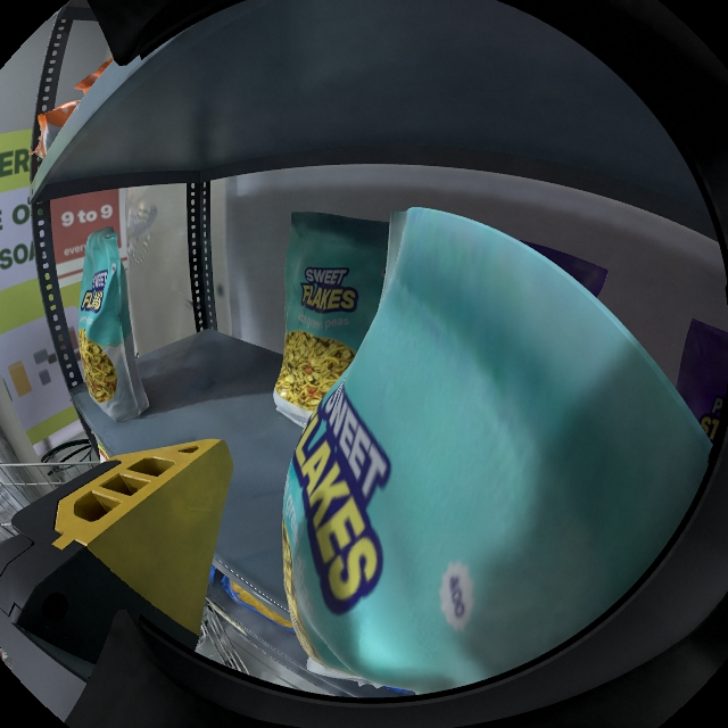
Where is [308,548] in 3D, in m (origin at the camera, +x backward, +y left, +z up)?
(-0.111, 0.022, -0.072)

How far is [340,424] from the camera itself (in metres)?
0.124

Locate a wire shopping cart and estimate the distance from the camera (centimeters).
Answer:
[205, 621], 68.3 centimeters

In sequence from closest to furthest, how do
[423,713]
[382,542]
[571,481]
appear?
[423,713]
[571,481]
[382,542]

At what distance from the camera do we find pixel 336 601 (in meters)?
0.087

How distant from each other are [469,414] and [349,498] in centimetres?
6.7

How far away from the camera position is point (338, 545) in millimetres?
102

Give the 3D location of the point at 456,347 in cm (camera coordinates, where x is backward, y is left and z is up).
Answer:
(-6.6, -2.0, 0.3)

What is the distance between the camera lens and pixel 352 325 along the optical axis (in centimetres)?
38.9

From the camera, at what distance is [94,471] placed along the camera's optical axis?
0.060 meters

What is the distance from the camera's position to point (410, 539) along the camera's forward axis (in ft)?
0.241

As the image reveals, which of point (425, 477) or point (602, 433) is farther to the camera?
point (425, 477)

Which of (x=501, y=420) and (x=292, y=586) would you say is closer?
(x=501, y=420)

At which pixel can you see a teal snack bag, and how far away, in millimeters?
(102, 331), 336 millimeters

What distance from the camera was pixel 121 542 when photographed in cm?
4.5

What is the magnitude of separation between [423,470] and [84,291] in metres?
0.549

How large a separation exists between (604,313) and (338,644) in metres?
0.111

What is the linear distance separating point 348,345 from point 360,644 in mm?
346

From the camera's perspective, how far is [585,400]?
0.030m
